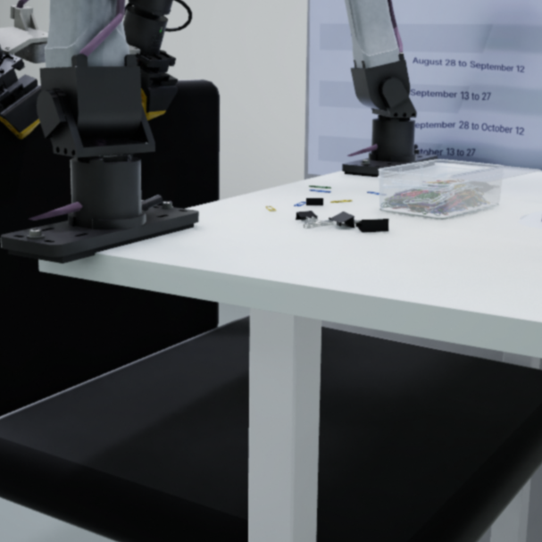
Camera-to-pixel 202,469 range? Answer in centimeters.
101.2 cm.

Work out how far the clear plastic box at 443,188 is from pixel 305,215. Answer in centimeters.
14.2 cm.

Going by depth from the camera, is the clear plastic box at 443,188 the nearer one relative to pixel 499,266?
No.

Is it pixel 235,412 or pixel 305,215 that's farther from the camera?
Pixel 235,412.

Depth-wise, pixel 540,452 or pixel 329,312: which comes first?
Pixel 329,312.

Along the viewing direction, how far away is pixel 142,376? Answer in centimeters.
128.6 cm.

